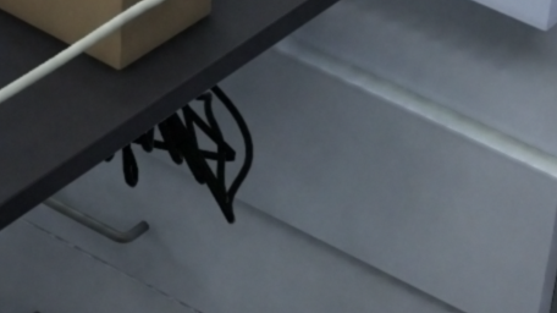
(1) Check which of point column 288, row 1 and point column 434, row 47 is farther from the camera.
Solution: point column 434, row 47
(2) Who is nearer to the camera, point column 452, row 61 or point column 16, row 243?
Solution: point column 452, row 61
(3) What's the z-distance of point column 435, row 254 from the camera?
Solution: approx. 5.2 feet
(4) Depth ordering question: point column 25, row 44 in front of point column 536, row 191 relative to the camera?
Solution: yes
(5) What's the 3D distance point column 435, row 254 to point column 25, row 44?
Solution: approx. 1.5 feet
